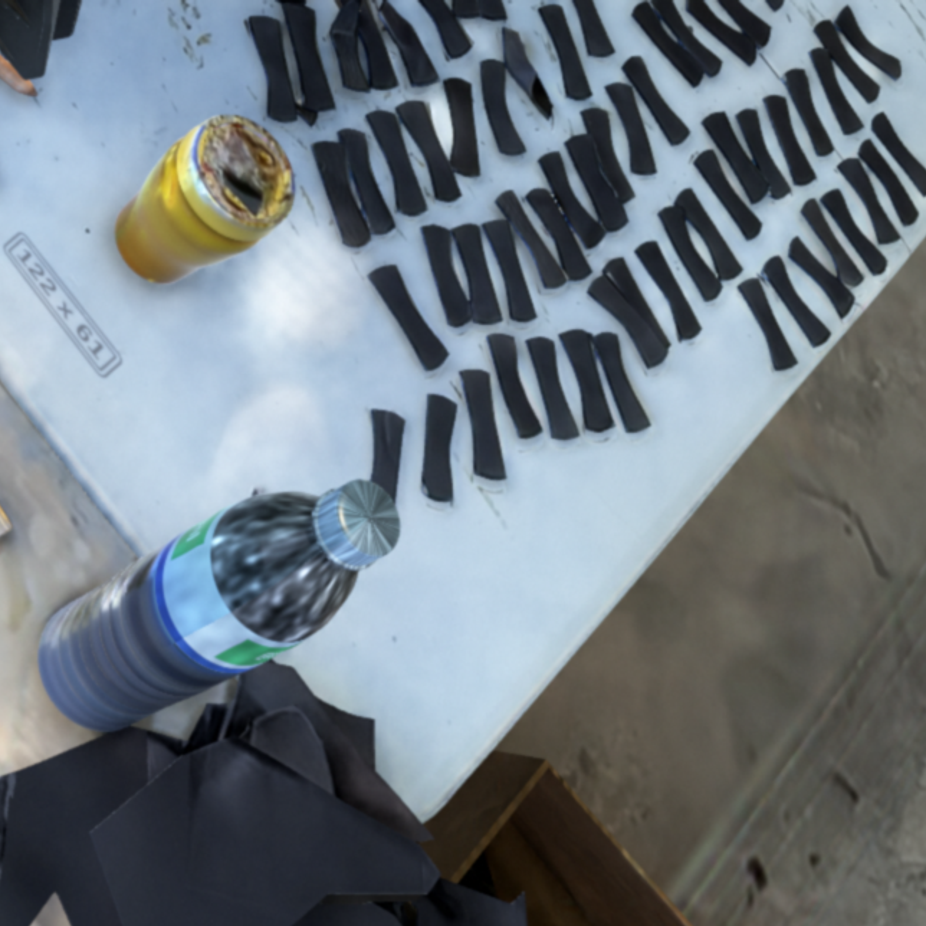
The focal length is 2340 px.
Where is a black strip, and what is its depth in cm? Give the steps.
Pixel: (652, 256)
Edge pixels: (643, 243), (693, 337)
Apparent span = √((693 - 643)² + (337 - 243)²) = 106 px
Real span ≈ 6.1 cm
Distance from the camera = focal length × real span / apparent span = 2340 × 6.1 / 106 = 134.7 cm
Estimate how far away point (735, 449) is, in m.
1.33
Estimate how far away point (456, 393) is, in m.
1.22
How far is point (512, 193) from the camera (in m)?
1.29
